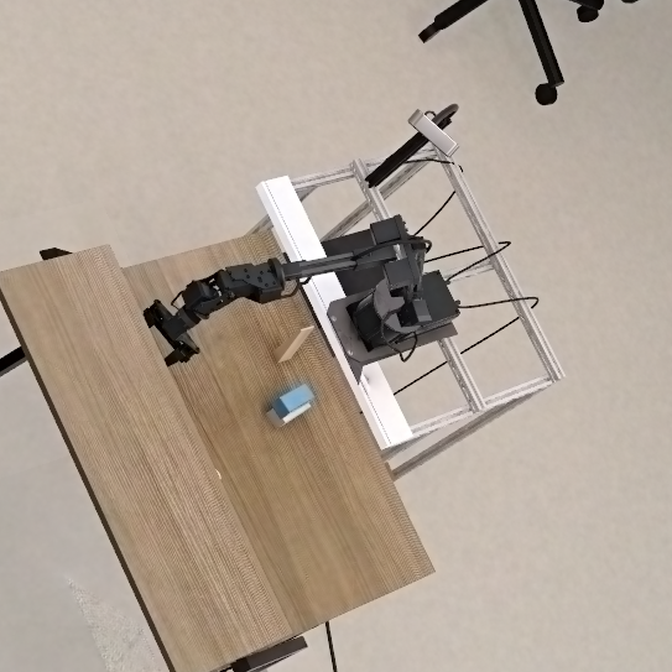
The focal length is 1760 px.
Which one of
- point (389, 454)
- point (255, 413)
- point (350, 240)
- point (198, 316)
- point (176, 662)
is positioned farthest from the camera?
point (350, 240)

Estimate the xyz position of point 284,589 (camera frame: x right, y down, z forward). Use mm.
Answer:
(-79, 386, 2677)

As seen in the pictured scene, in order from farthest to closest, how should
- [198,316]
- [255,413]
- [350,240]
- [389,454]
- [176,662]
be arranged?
[350,240]
[389,454]
[255,413]
[198,316]
[176,662]

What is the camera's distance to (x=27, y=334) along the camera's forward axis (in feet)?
8.077

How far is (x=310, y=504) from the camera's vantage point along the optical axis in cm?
276.8

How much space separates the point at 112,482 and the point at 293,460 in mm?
425

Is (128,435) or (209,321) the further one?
(209,321)

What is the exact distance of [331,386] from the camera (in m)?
2.886

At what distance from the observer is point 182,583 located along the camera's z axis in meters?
2.431

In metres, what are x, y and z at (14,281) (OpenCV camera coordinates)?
(-0.454, -0.077, 2.485)

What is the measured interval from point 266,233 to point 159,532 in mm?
684

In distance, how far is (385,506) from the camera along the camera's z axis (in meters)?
2.845

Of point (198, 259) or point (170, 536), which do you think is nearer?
point (170, 536)

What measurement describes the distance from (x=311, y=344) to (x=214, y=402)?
0.230 metres

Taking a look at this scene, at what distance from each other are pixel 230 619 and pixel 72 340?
0.452 m

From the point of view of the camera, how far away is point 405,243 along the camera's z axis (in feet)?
8.601

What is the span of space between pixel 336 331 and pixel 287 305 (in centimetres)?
10.0

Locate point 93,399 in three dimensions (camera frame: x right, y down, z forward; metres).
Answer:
(-0.341, 0.089, 2.476)

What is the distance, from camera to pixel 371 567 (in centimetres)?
278.2

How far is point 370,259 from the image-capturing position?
2633 mm

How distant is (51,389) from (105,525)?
0.673ft

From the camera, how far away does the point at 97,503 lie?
2.415m

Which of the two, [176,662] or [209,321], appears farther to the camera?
[209,321]
